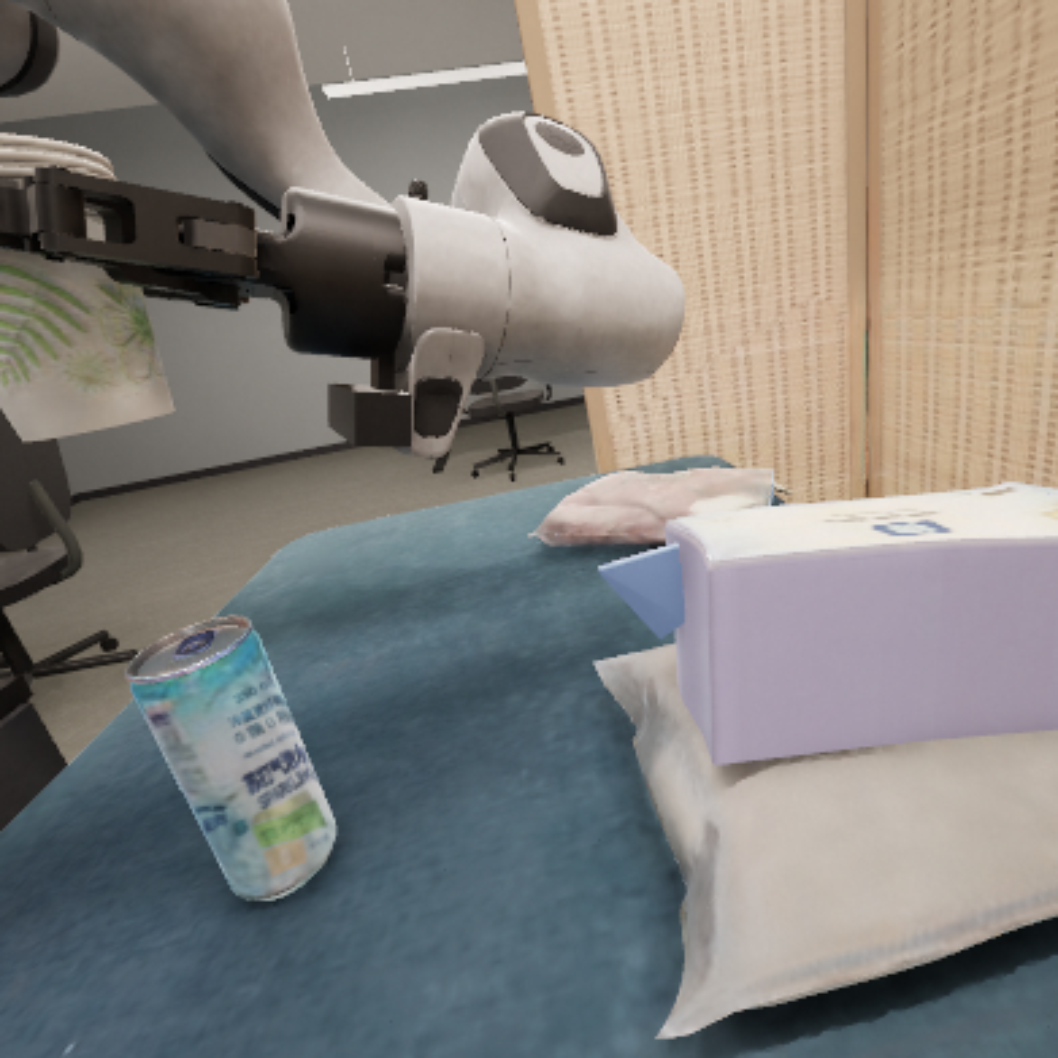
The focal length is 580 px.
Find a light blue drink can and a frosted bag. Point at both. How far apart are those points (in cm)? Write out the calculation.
Light blue drink can: pixel (280, 818), depth: about 30.0 cm
Frosted bag: pixel (642, 520), depth: about 65.0 cm
Difference across the image: about 24.7 cm
Depth difference = 65.0 - 30.0 = 35.0 cm
Total distance = sqrt(difference across the image^2 + depth difference^2) = sqrt(24.7^2 + 35.0^2) = 42.8 cm
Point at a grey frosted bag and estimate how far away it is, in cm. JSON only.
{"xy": [932, 826], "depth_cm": 24.1}
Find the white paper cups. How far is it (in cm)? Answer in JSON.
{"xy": [31, 309], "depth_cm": 21.1}
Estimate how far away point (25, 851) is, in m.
0.374
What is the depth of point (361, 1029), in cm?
24.6
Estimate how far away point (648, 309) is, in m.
0.339
